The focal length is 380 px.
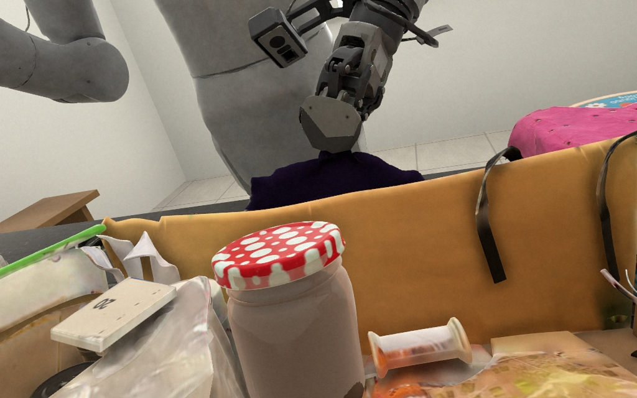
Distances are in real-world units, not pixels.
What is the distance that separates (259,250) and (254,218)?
0.052 meters

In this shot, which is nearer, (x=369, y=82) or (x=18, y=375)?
(x=18, y=375)

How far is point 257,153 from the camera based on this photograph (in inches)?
22.24

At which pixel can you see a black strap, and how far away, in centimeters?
(497, 274), 20.6 centimeters

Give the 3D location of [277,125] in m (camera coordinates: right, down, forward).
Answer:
(-0.058, -0.103, 0.532)

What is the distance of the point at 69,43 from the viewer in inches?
22.39

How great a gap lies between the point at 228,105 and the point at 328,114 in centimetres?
21.8

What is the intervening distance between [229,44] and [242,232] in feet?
1.144

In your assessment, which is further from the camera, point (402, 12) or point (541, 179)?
point (402, 12)

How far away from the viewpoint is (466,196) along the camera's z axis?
203 millimetres

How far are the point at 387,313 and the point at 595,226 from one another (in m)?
0.120

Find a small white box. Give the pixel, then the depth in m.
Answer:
(139, 300), 0.155 m

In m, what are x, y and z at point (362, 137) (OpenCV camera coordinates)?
(0.082, -0.113, 0.698)

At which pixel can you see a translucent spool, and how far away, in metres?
[454, 334], 0.183 metres

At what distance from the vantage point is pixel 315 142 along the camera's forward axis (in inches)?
14.72

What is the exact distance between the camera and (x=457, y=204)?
205 millimetres

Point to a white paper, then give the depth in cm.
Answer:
(170, 277), 22.5 cm

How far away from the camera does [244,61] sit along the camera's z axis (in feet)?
1.632

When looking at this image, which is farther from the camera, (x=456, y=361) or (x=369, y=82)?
(x=369, y=82)

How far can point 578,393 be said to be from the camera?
0.153 meters

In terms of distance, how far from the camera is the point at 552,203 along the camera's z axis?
197mm
